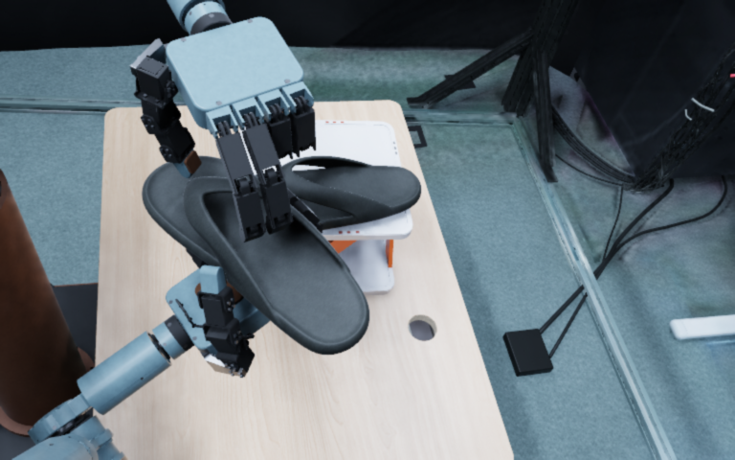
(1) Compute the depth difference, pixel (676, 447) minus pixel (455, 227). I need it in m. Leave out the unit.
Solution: -0.33
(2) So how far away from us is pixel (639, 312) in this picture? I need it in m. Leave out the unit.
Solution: 1.95
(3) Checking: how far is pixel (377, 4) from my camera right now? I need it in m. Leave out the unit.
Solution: 2.35
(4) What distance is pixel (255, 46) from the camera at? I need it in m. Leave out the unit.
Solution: 0.64
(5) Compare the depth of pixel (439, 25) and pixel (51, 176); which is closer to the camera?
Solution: pixel (51, 176)
